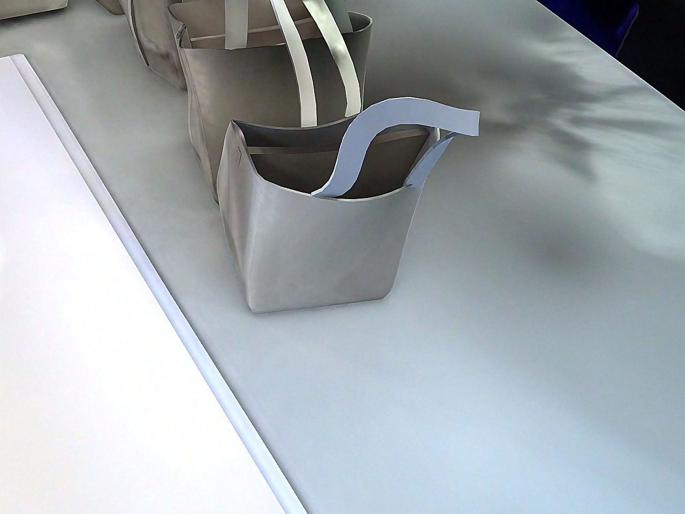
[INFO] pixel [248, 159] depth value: 18.3 in
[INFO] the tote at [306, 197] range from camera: 17.8 in
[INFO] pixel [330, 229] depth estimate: 19.4 in
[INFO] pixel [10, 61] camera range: 31.3 in
